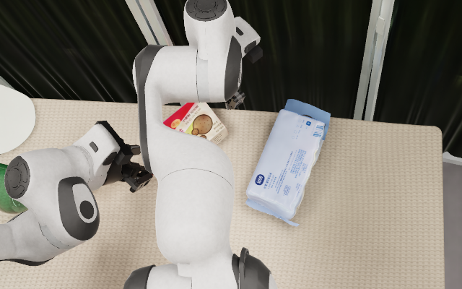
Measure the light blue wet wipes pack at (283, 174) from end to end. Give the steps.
True span ≈ 25.2 cm
Opposite edges: (270, 214), (307, 103)
Span in the image = √((307 - 270)² + (214 - 103)²) = 117 px
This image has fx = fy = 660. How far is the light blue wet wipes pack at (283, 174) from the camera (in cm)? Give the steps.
Depth = focal length · true span / span in the image = 660 · 25.2 / 117 = 142.2 cm
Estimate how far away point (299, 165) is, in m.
1.326
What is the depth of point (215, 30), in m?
1.069
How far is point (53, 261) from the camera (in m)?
1.392
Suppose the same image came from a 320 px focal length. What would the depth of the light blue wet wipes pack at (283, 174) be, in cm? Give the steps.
Depth = focal length · true span / span in the image = 320 · 25.2 / 117 = 68.9 cm
